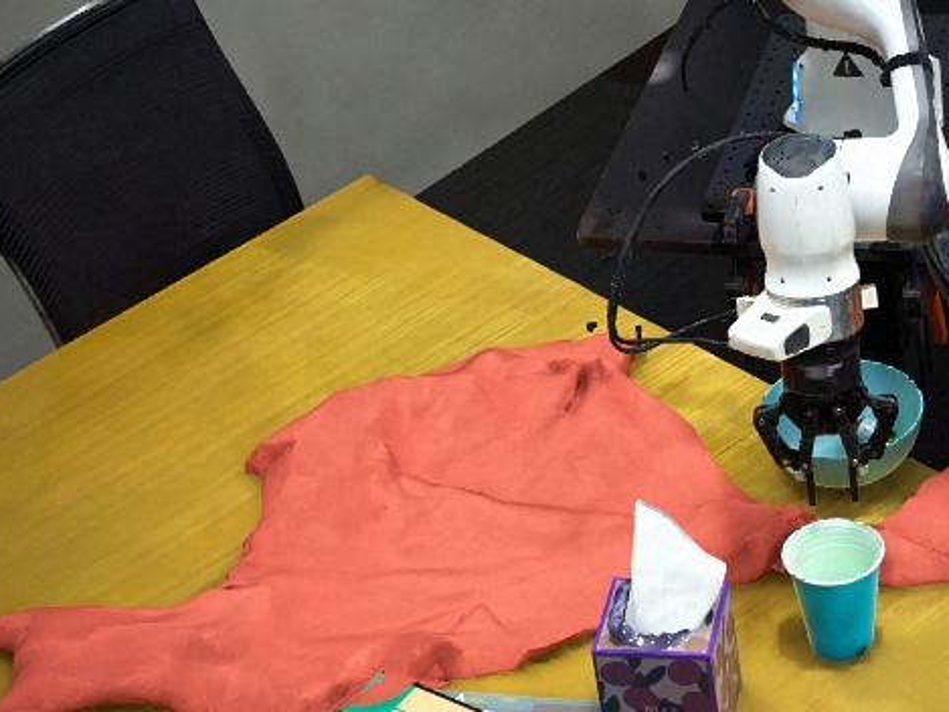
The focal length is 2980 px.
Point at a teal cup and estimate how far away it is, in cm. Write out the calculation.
Location: (842, 619)
Opposite edges: (822, 520), (866, 651)
Size in the image = √((866 − 822)² + (651 − 520)²) = 138 px
True size ≈ 13.3 cm
Distance from the camera = focal length × true size ÷ size in the image = 2980 × 13.3 ÷ 138 = 287.2 cm
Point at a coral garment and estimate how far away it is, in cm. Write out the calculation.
Location: (500, 498)
Opposite edges: (14, 658), (703, 443)
Size in the image = √((703 − 14)² + (658 − 443)²) = 722 px
True size ≈ 74.5 cm
Distance from the camera = focal length × true size ÷ size in the image = 2980 × 74.5 ÷ 722 = 307.5 cm
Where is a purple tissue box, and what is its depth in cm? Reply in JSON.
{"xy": [684, 676], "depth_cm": 273.7}
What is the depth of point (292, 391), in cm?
335.2
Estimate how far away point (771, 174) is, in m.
2.68
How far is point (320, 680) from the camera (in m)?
2.90
